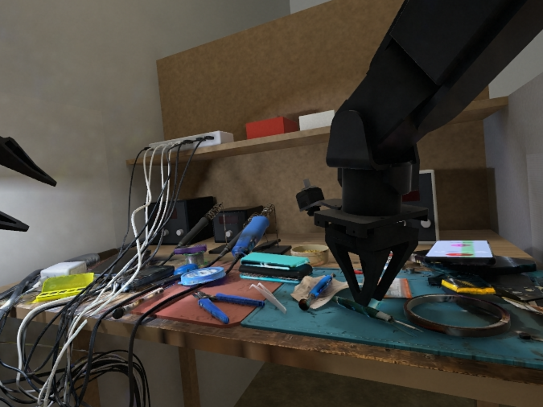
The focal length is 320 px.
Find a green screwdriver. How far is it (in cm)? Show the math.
Pixel: (361, 310)
Opposite edges: (332, 297), (421, 332)
Size in pixels = sqrt((421 - 332)**2 + (332 - 297)**2) = 96 px
Physical size ~ 10.2 cm
Distance from the camera = focal length * physical size / size in pixels = 320 * 10.2 / 96 = 34.0 cm
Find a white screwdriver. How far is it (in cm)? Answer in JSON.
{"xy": [120, 314], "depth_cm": 39.6}
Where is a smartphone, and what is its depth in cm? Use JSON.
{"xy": [482, 248], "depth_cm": 42.8}
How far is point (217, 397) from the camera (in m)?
1.313
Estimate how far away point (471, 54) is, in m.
0.208
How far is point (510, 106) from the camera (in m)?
0.544
